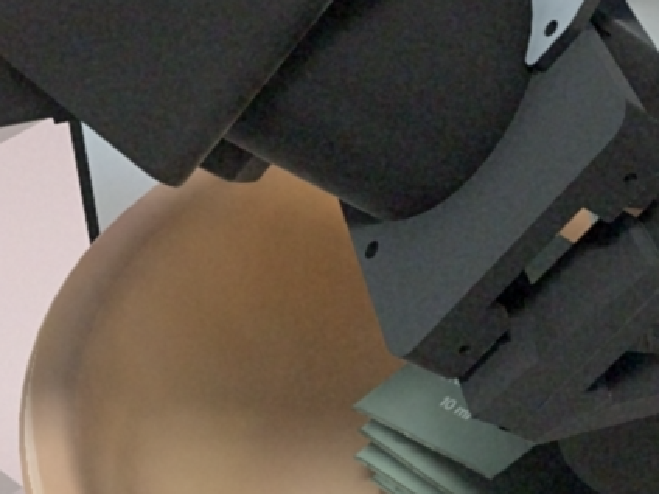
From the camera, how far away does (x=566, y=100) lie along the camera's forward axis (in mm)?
265

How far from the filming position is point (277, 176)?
0.524 metres

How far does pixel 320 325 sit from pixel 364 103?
0.287 meters

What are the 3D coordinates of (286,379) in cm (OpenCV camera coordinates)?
(-1.5, 4.7, 53.7)

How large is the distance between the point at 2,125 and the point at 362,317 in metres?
0.311

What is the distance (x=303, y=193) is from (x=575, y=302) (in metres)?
0.264

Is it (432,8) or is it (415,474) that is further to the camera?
(415,474)

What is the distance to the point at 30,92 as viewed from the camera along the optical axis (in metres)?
0.251

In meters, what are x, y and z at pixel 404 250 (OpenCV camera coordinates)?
(0.014, 0.001, 0.287)

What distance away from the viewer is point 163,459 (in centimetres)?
48.3

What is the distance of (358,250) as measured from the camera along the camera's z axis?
0.301 meters

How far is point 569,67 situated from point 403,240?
0.047m

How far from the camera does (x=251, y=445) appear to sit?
20.48 inches

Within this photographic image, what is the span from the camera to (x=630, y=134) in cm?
25.1

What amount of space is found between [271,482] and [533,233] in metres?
0.278

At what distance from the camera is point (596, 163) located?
0.253m

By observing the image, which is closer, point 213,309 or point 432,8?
point 432,8

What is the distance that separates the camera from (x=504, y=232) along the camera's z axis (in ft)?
0.867

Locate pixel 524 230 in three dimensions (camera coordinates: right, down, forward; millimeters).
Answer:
(34, -3, 260)
